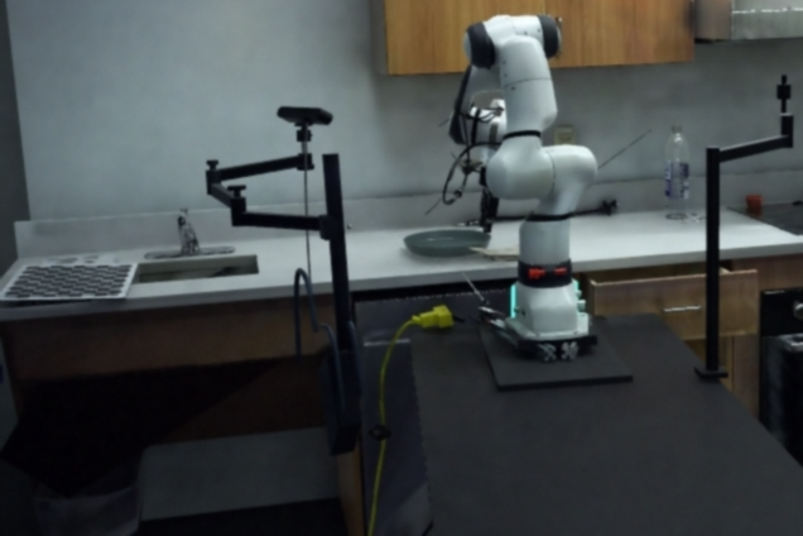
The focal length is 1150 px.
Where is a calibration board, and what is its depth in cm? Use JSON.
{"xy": [68, 286], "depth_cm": 289.7}
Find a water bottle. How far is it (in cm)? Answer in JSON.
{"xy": [677, 173], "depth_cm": 355.1}
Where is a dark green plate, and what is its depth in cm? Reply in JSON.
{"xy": [451, 242], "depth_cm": 331.9}
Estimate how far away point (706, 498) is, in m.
1.748
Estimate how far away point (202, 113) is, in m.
3.396
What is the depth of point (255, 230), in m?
3.475
